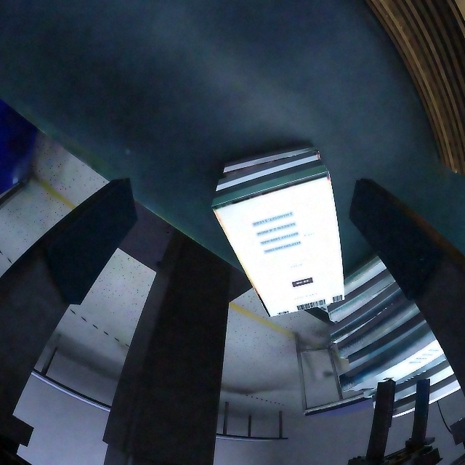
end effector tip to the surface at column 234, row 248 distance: 0.104 m
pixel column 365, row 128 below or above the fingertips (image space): above
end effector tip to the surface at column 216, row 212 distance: 0.082 m
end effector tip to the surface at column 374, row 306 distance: 0.269 m
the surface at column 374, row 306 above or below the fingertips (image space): below
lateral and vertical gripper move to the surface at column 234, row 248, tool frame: left: 0.004 m, down: 0.075 m
